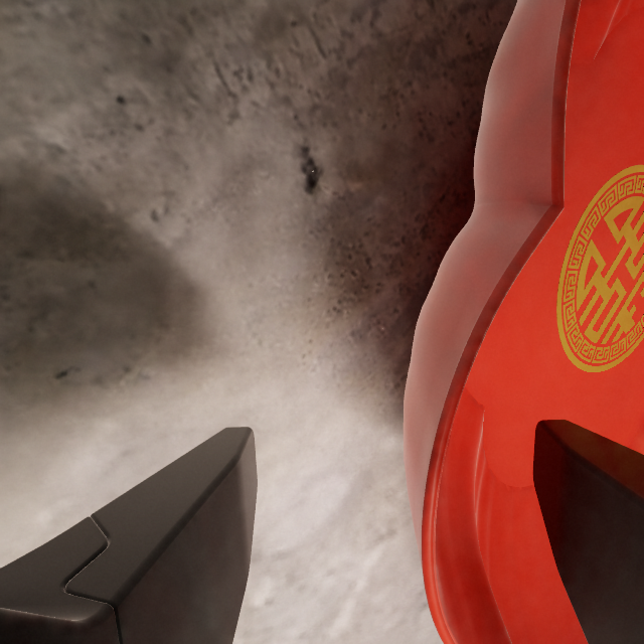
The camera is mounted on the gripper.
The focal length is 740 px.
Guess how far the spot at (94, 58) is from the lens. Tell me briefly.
About 4.2 inches from the camera.

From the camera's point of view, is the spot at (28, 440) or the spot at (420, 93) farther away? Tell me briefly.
The spot at (420, 93), I'd say.

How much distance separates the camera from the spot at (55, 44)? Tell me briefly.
The camera is 4.1 inches from the spot at (55, 44).

